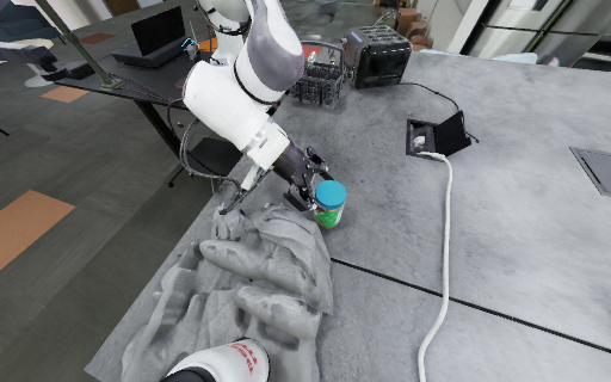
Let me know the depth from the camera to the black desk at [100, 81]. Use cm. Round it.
101
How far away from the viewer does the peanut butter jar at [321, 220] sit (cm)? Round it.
48
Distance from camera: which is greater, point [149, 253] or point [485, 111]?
point [149, 253]
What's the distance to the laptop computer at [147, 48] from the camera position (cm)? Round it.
102
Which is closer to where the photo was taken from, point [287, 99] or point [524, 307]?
point [524, 307]
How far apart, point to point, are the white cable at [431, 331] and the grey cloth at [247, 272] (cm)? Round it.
38
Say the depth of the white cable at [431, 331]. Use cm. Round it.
37
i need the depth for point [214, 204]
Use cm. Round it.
57
